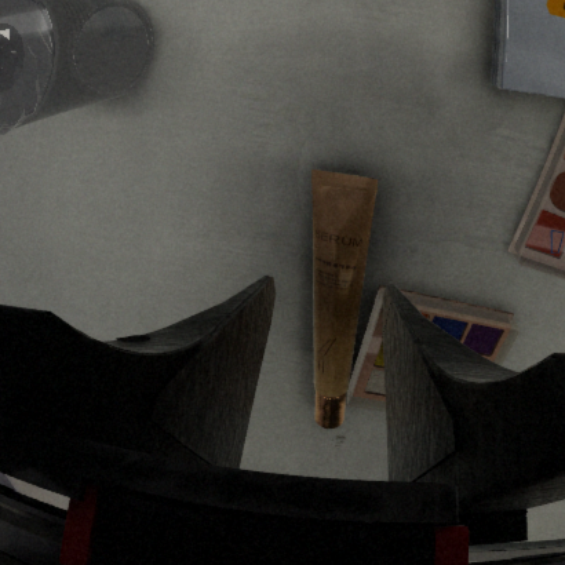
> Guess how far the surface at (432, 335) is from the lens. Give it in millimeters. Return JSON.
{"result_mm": 91}
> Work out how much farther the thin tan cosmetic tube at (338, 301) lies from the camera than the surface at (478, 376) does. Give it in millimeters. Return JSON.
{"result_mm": 114}
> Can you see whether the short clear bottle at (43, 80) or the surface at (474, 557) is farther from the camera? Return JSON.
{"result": "surface at (474, 557)"}
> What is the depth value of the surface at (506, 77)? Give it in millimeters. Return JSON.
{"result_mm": 117}
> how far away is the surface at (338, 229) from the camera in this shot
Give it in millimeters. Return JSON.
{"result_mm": 164}
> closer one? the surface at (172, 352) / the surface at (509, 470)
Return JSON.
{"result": "surface at (509, 470)"}
